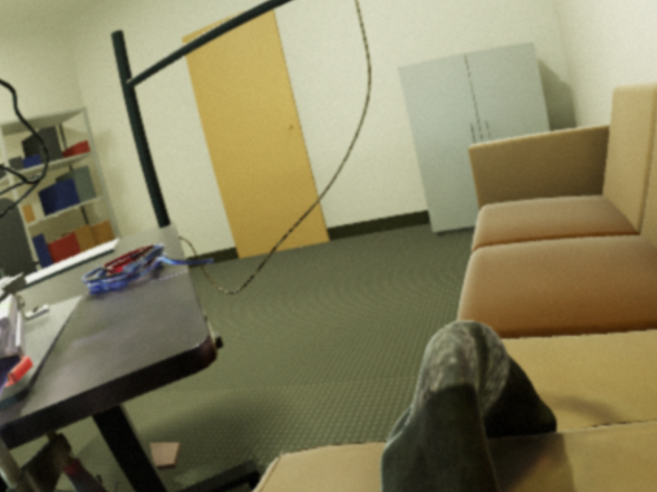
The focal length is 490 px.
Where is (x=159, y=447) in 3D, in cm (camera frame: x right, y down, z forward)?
(-61.6, 68.6, 155.0)

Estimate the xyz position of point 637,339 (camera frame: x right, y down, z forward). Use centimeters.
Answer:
(49.0, 14.2, 65.3)

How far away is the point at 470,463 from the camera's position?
12.8cm

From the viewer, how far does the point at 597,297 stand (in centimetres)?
82.1

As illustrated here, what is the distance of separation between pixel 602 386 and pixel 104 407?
58.7cm

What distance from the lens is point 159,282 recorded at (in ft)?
1.896

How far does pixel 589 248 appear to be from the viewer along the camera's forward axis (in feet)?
3.562

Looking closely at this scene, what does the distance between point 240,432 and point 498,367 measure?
1.550m

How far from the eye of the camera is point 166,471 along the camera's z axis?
1434 mm

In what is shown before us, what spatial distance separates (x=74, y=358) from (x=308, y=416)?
1.256m

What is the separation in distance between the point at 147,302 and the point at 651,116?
127.8 centimetres

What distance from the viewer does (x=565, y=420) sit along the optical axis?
511mm

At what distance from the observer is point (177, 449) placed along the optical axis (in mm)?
1514

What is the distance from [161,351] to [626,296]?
2.706 ft

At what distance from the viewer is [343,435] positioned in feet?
4.555

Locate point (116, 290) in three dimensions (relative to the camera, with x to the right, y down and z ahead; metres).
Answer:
(-0.286, 0.052, 0.612)

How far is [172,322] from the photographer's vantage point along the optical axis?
16.18 inches

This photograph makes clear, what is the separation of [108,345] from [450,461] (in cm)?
35.5
